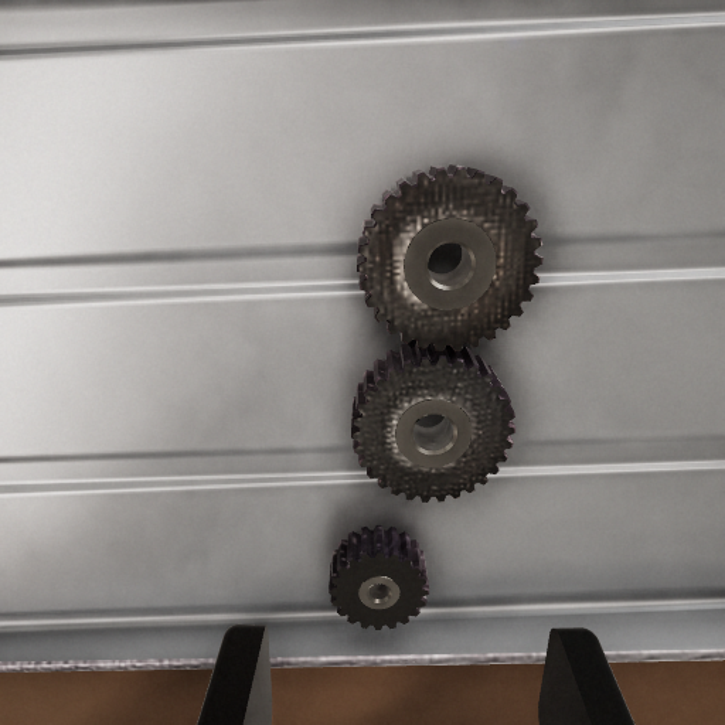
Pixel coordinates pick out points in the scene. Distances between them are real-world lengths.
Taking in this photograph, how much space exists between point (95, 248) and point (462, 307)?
70 millimetres

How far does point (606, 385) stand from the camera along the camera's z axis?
12.1 cm

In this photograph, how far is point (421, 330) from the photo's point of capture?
0.105 meters

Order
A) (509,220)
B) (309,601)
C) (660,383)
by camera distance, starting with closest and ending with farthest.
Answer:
(509,220) < (660,383) < (309,601)

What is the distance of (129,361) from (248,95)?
5.7 cm

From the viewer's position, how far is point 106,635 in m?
0.143

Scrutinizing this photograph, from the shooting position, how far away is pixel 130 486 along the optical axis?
0.130m

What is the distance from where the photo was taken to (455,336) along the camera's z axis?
106 millimetres

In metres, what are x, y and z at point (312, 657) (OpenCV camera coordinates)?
(-0.012, 0.069, 0.135)

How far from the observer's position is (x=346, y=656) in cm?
13.4

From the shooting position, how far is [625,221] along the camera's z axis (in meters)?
0.109

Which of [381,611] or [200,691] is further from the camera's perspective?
[200,691]

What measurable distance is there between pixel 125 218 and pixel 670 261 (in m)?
0.105

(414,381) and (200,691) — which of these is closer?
(414,381)

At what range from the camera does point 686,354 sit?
0.118 m

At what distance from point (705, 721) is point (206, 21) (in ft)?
0.689

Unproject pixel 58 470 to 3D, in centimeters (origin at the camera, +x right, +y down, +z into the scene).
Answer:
(-6.8, 2.4, 13.0)
